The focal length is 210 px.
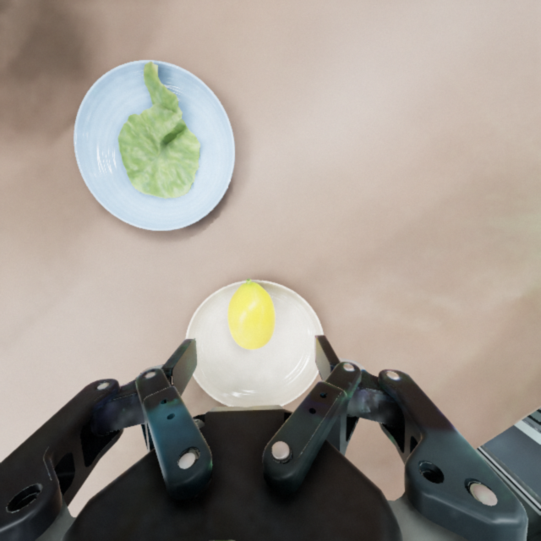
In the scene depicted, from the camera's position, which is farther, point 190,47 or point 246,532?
point 190,47

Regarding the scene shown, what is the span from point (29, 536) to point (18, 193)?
16.38 inches

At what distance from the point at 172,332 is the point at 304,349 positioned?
0.207m

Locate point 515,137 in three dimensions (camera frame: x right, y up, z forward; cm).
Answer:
(34.3, 18.6, 28.9)

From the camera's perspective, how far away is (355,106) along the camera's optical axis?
28.0 cm

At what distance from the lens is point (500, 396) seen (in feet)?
1.132

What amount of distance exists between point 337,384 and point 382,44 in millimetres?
407

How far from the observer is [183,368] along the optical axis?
12.4 centimetres

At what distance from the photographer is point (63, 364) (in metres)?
0.325

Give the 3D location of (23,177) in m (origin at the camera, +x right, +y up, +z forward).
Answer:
(-0.343, 0.128, 0.286)

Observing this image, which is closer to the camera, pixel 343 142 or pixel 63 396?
pixel 343 142

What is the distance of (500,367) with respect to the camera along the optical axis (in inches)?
13.28

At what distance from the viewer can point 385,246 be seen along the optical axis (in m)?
0.307

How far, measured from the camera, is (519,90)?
0.920ft

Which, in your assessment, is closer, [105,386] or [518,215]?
[105,386]

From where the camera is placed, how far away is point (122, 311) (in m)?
0.314

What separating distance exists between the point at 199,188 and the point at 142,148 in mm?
89
